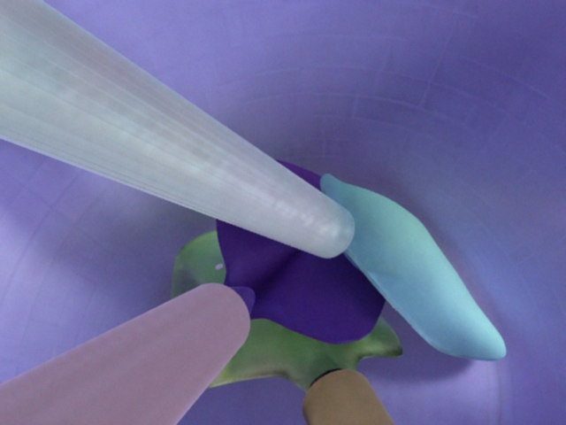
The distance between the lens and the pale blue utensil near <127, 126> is 7.2cm.
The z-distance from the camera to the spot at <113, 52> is 7.2cm.
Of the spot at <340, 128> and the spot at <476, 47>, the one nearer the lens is the spot at <476, 47>.
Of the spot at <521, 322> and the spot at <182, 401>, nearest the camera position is the spot at <182, 401>.
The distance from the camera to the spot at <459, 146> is 15.2cm.
